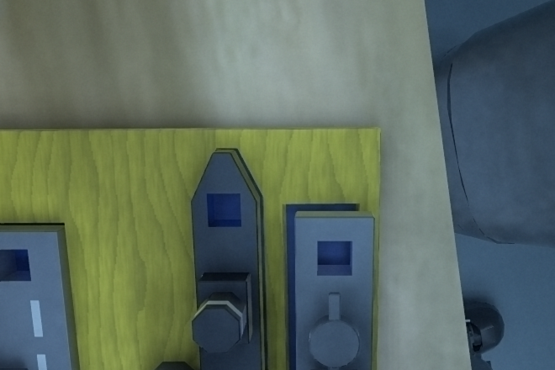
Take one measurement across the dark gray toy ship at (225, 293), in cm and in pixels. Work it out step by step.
Real size ≈ 1.5 cm
Opposite edges: (196, 294), (262, 292)
Apparent size = √((262 - 196)² + (294 - 292)²) = 66 px
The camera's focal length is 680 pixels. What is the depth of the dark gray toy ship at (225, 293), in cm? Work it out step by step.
Distance = focal length × real size / apparent size = 680 × 1.5 / 66 = 15.5 cm
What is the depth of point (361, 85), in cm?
16.1
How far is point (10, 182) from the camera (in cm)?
15.8
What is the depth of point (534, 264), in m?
0.860
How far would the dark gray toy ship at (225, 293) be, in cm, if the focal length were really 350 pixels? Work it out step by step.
Distance = focal length × real size / apparent size = 350 × 1.5 / 66 = 8.0 cm
